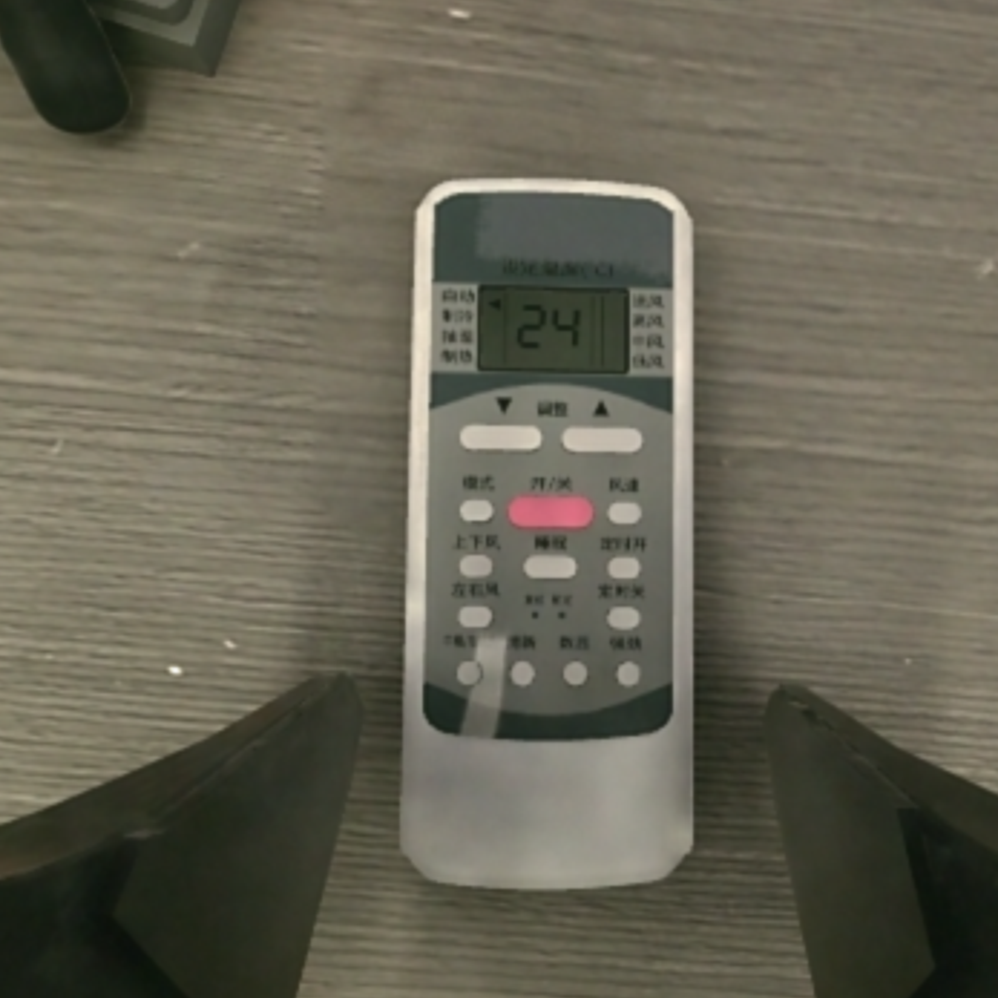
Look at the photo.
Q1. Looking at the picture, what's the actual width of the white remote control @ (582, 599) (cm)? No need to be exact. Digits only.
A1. 5

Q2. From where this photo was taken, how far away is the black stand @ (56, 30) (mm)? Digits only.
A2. 143

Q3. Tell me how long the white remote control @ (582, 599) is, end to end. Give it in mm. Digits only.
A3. 132

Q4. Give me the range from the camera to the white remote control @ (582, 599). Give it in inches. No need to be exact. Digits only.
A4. 6

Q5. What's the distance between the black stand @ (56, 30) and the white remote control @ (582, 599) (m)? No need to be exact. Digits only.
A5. 0.14

